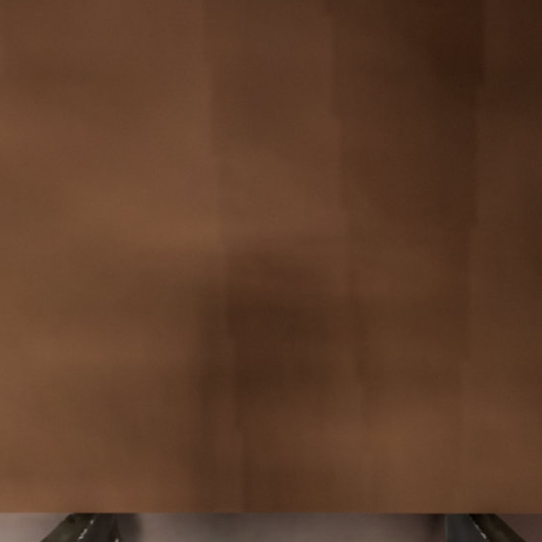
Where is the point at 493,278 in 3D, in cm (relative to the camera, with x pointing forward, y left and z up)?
(6.5, -3.9, -0.1)

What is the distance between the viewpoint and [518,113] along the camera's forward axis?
0.060 metres

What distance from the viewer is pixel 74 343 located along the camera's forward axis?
0.071m

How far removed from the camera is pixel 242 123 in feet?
0.205

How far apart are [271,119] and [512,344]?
0.058 metres

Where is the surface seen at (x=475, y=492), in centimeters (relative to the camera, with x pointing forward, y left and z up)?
(7.4, -4.1, -4.4)

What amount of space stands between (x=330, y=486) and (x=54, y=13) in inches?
3.72

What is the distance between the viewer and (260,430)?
0.073 meters

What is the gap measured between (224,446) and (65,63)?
71 millimetres

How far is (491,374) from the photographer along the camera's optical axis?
2.71 inches

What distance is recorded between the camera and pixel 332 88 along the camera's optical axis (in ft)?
0.200

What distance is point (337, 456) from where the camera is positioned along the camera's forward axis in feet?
0.241

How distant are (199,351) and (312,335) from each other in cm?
2.1

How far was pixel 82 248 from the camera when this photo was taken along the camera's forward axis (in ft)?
0.222

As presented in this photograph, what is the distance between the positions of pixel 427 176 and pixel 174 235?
0.142ft

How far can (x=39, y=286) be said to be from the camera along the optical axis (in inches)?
2.74

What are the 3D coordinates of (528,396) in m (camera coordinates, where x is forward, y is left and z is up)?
(0.069, -0.048, -0.024)

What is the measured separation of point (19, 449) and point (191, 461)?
0.034 meters
